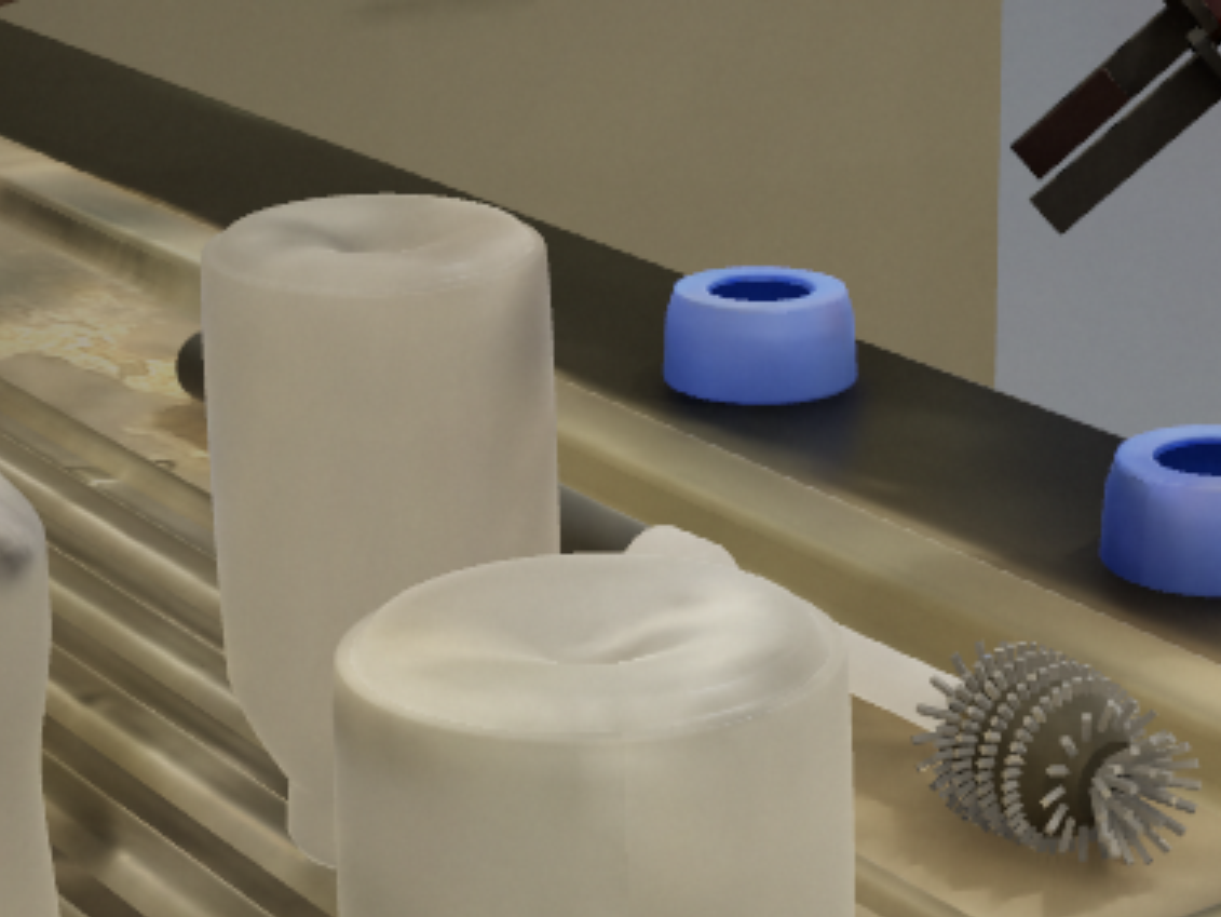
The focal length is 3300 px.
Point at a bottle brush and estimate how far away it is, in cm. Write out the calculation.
Pixel: (1041, 737)
Opposite edges: (971, 819), (1045, 646)
Apparent size = sqrt((1045 - 971)**2 + (819 - 646)**2) = 188 px
Physical size ~ 3.1 cm
Distance from the camera = focal length * physical size / apparent size = 3300 * 3.1 / 188 = 54.4 cm
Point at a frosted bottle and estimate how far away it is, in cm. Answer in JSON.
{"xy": [636, 860], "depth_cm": 31.5}
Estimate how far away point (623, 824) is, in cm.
31.4
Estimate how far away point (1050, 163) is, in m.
1.493
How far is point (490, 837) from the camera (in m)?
0.315
